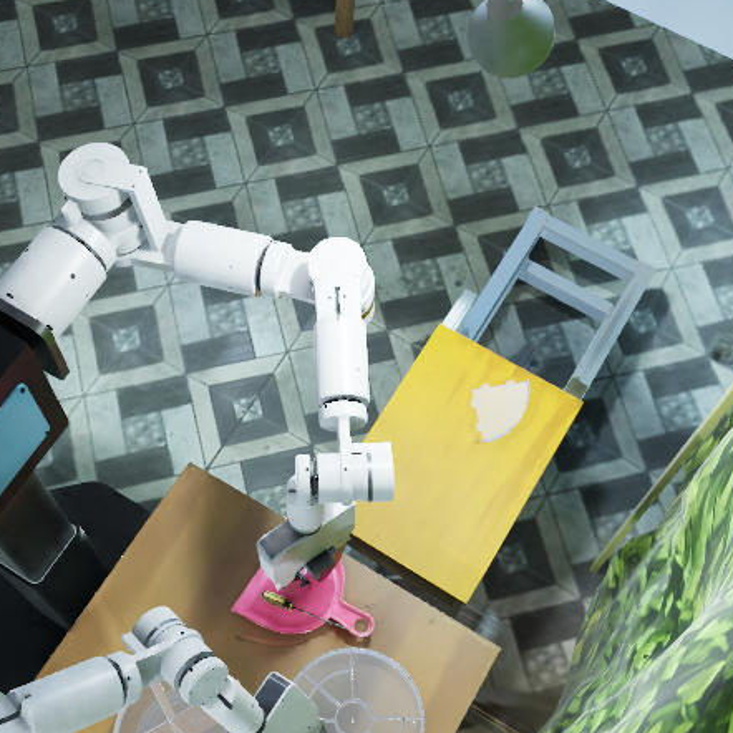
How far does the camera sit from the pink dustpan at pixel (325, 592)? About 1.83 meters.
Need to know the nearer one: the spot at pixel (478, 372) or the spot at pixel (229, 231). The spot at pixel (229, 231).
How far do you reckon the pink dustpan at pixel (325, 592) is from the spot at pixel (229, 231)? About 0.63 meters.
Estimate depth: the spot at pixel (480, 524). About 2.00 meters.
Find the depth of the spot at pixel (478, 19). About 1.14 meters.
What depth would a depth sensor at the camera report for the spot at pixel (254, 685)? About 1.76 meters.
